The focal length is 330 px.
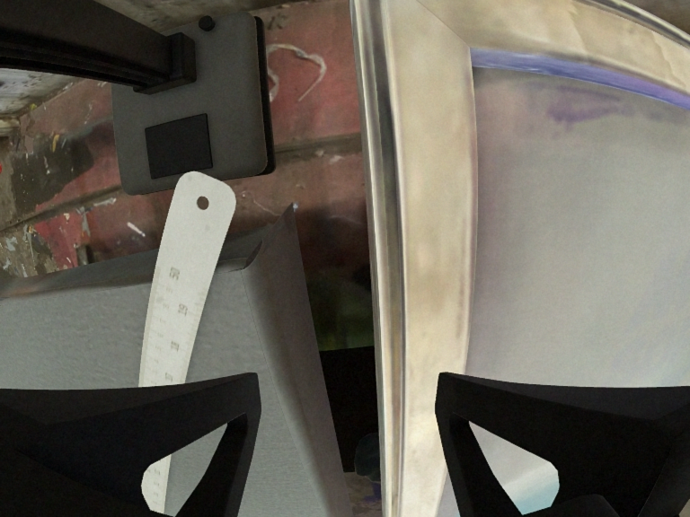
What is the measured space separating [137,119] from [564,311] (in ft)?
3.317

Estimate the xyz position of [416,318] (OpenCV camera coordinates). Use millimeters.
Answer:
(28, 23, 125)

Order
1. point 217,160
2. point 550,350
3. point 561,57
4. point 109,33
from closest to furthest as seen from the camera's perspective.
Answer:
point 561,57, point 550,350, point 109,33, point 217,160

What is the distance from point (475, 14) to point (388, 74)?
0.040m

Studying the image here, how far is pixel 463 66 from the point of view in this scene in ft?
0.304

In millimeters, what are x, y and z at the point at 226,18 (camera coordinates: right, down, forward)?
(-309, -629, 663)

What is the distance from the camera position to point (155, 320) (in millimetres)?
151

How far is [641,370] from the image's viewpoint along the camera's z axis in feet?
0.569

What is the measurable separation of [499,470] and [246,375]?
230mm

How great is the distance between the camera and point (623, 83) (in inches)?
3.89

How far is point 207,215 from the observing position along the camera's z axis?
0.134m

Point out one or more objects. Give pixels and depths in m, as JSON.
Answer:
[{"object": "white ruler", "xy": [188, 248], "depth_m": 0.138}]

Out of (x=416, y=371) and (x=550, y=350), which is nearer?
(x=416, y=371)

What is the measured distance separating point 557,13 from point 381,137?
89mm

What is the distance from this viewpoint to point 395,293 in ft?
0.417

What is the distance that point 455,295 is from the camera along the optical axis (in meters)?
0.122

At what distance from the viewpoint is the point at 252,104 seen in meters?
0.756

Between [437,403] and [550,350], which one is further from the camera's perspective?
[550,350]
